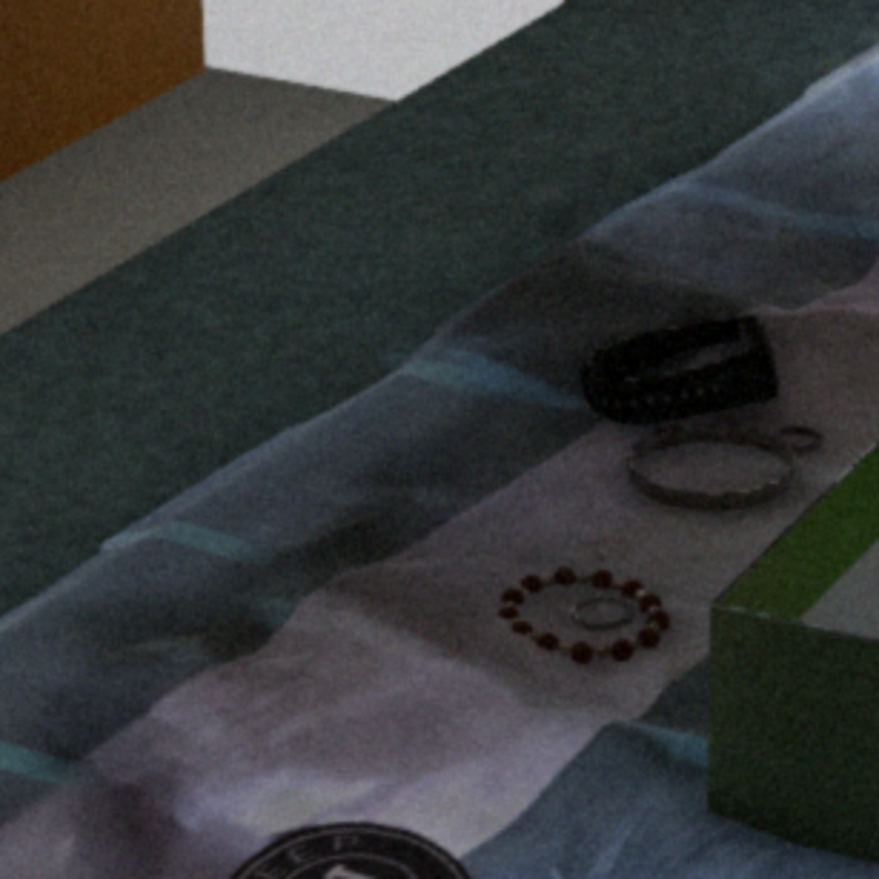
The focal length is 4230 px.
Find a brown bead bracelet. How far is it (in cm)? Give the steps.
Pixel: (508, 599)
Opposite edges: (498, 610), (669, 622)
Size in the image = sqrt((669 - 498)^2 + (622 - 610)^2) = 171 px
Actual size: about 5.6 cm
Distance = focal length * actual size / size in the image = 4230 * 5.6 / 171 = 138.5 cm
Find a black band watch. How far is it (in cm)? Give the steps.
Pixel: (617, 402)
Opposite edges: (584, 391), (772, 353)
Size in the image = sqrt((772 - 584)^2 + (391 - 353)^2) = 192 px
Actual size: about 6.9 cm
Distance = focal length * actual size / size in the image = 4230 * 6.9 / 192 = 152.0 cm
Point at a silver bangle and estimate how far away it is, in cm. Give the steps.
Pixel: (648, 488)
Opposite edges: (627, 466), (798, 466)
Size in the image = 798 - 627 = 171 px
Actual size: about 6.1 cm
Distance = focal length * actual size / size in the image = 4230 * 6.1 / 171 = 150.9 cm
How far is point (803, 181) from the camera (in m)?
1.743
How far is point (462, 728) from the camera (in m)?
1.322
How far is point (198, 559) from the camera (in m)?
1.439
